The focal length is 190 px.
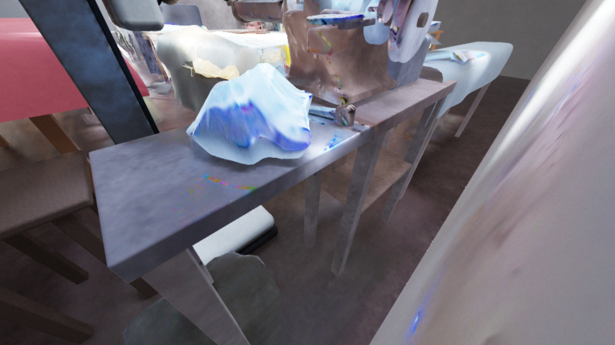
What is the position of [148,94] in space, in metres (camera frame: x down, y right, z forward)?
(-0.324, -0.680, 0.797)

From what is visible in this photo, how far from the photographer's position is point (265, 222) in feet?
3.07

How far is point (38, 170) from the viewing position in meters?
0.58

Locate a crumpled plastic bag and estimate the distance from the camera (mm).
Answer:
[273, 108], 286 mm

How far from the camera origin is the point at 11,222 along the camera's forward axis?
1.433 feet

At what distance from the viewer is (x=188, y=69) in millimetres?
1411

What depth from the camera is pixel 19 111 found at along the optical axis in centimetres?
58.7

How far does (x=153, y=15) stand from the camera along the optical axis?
0.46 m

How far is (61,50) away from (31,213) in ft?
1.31

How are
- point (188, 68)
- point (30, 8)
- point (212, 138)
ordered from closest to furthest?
point (212, 138) → point (30, 8) → point (188, 68)

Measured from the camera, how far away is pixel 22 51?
21.46 inches

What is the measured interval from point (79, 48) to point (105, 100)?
11.4 centimetres

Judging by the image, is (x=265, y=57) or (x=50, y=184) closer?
(x=50, y=184)

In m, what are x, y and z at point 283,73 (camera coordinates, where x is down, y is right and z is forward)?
(-0.623, -0.172, 1.224)

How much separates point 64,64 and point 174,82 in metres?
1.44

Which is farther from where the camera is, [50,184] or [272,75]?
[50,184]

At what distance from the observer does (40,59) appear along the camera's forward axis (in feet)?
1.87

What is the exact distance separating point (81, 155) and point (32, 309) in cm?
47.7
